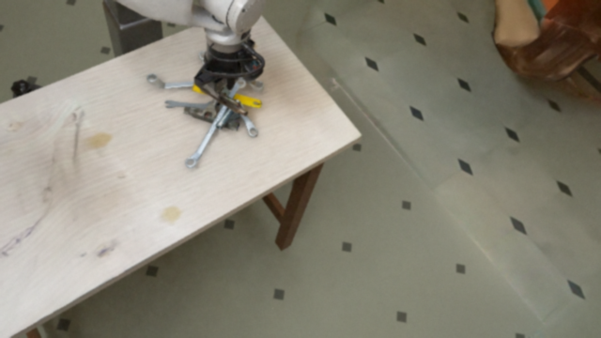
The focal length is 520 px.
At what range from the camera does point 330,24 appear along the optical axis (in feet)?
7.60

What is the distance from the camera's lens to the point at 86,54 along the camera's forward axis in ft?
6.68

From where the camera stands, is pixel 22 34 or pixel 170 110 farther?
pixel 22 34

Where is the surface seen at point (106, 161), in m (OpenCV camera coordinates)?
(-0.385, -0.014, 1.042)

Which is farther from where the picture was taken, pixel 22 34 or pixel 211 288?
pixel 22 34

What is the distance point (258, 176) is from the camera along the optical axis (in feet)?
3.54

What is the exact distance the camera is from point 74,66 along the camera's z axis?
2004 mm

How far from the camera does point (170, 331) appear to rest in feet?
5.26

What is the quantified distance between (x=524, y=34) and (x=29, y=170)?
5.159ft

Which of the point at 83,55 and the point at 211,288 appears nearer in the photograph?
the point at 211,288

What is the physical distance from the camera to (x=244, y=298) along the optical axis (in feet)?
5.53

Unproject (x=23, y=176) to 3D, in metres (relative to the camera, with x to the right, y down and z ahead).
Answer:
(-0.527, 0.015, 1.000)

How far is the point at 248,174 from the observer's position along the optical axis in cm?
107.8

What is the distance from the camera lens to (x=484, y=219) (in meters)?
1.97

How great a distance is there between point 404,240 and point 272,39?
3.088 feet

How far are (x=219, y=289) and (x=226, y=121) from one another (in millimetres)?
777

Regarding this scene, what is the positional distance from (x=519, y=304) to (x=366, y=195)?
64.8 cm
